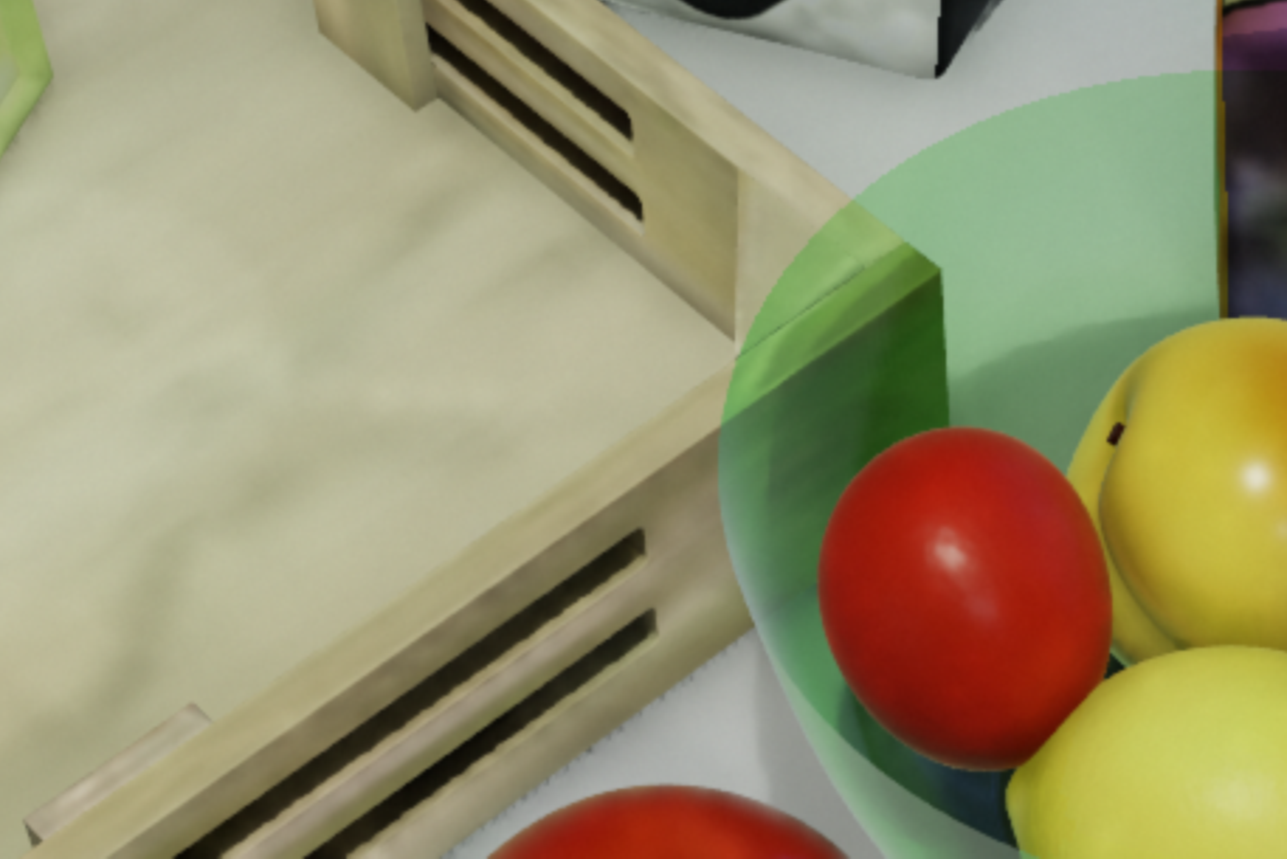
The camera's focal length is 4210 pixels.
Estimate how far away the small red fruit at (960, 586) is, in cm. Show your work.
Actual size ≈ 4.6 cm
Opposite edges: (852, 478), (1078, 705)
Size in the image = √((1078 − 852)² + (705 − 478)²) = 320 px
Distance from the camera = focal length × actual size / size in the image = 4210 × 4.6 / 320 = 60.5 cm
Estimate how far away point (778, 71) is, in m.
0.77
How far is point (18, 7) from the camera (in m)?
0.75
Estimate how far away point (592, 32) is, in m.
0.70
